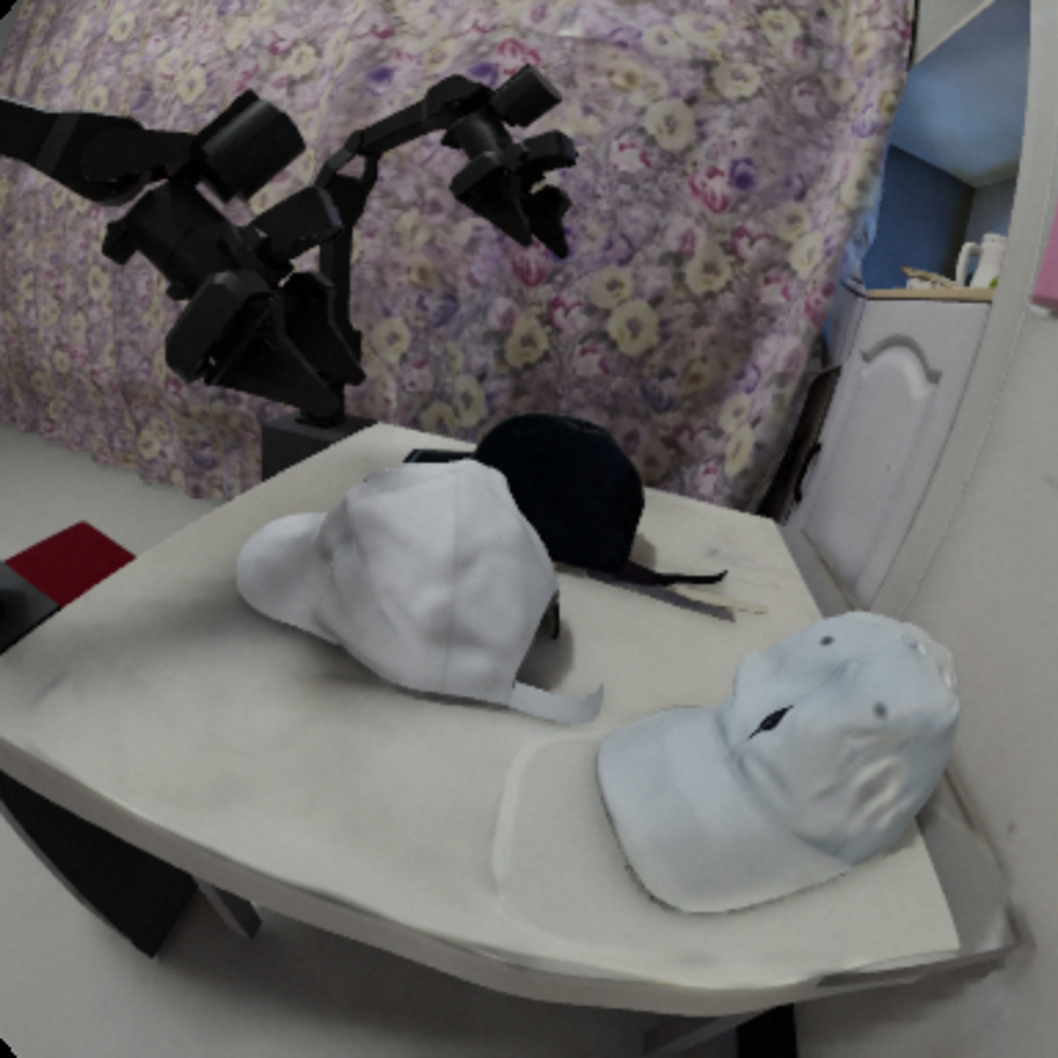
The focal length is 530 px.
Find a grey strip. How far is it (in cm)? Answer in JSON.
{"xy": [613, 577], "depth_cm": 51.9}
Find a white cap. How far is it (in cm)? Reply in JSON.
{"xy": [464, 568], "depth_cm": 31.8}
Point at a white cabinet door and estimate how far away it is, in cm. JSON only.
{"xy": [885, 433], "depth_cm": 67.2}
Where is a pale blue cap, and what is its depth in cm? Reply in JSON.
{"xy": [847, 764], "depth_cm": 24.4}
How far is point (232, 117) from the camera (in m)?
0.221
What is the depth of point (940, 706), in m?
0.243
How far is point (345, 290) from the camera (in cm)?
68.2
